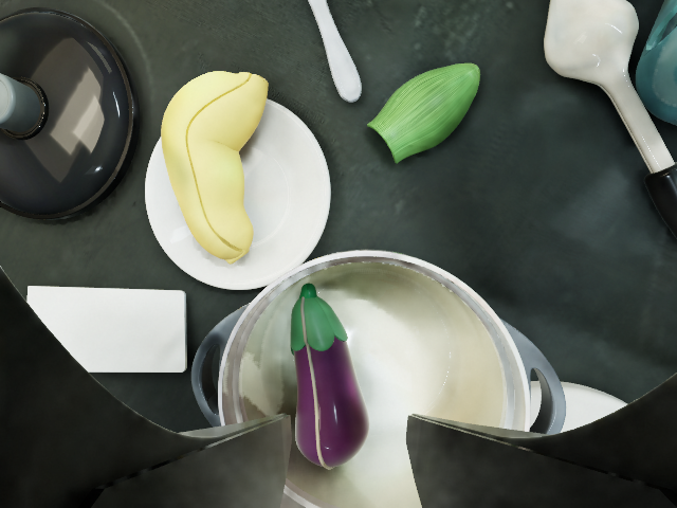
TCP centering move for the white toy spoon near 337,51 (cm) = left 0 / up 13
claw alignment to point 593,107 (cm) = right 12 / up 10
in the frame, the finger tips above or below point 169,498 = above
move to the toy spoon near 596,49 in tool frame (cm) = right 11 / up 13 / forward 8
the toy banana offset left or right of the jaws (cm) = left 6
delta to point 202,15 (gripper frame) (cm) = left 8 / up 15 / forward 13
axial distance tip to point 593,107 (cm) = 9
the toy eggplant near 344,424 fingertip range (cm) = 4
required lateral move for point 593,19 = right
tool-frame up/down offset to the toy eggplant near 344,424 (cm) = down 3
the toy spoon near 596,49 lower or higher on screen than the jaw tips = higher
